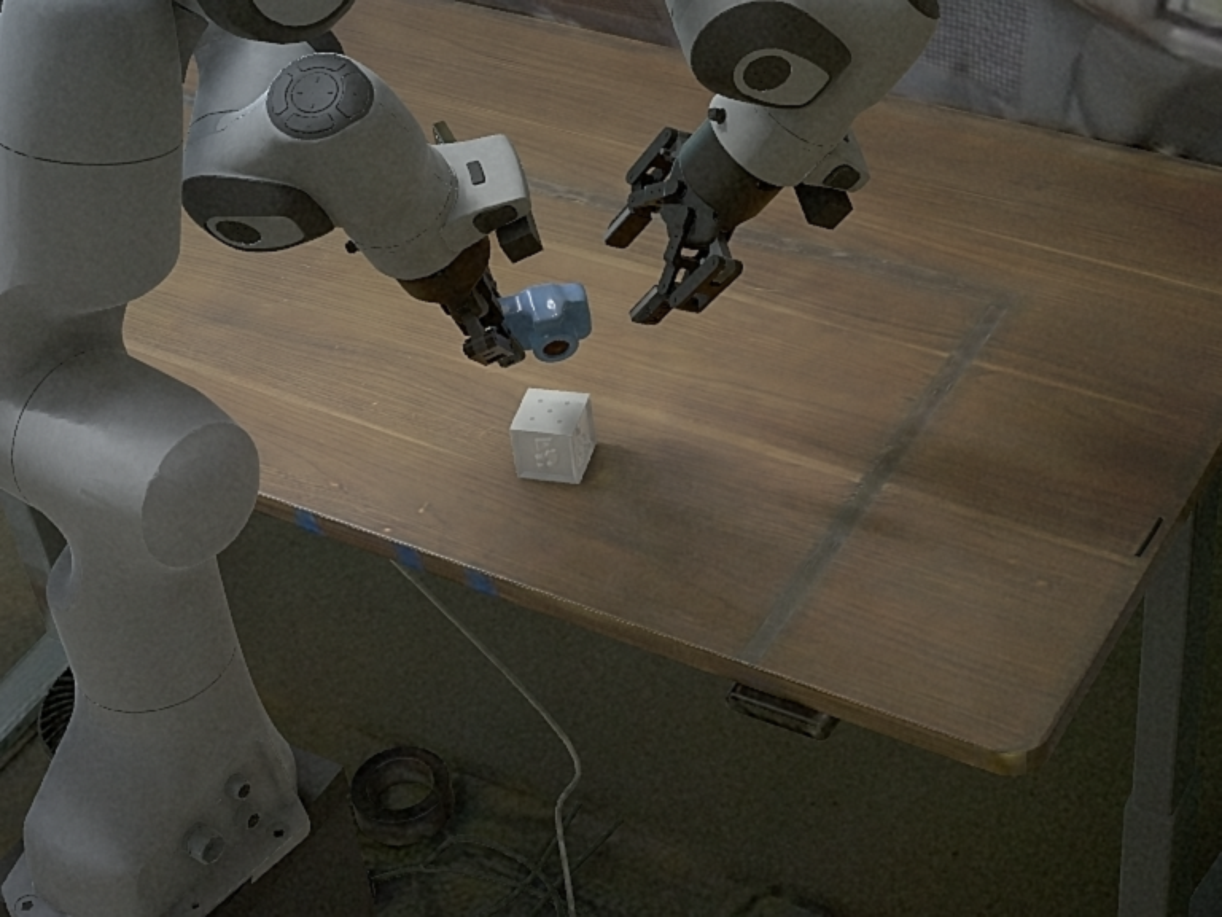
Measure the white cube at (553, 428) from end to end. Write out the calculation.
Actual size ≈ 7.4 cm
Opposite edges: (548, 480), (557, 390)
Apparent size = √((557 − 548)² + (480 − 390)²) = 90 px
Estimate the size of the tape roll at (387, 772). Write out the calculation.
Actual size ≈ 11.9 cm
Opposite edges: (353, 808), (451, 783)
Apparent size = √((451 − 353)² + (808 − 783)²) = 101 px
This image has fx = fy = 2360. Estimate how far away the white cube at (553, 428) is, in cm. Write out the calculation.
Distance = focal length × actual size / apparent size = 2360 × 7.4 / 90 = 194.0 cm
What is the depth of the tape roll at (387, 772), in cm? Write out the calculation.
Distance = focal length × actual size / apparent size = 2360 × 11.9 / 101 = 278.1 cm
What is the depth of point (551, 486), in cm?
191.5
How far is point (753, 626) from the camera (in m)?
1.770
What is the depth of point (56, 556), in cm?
296.3
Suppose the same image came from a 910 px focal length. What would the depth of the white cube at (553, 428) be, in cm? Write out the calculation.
Distance = focal length × actual size / apparent size = 910 × 7.4 / 90 = 74.8 cm
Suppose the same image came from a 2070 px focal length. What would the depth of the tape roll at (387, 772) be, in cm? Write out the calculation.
Distance = focal length × actual size / apparent size = 2070 × 11.9 / 101 = 243.9 cm
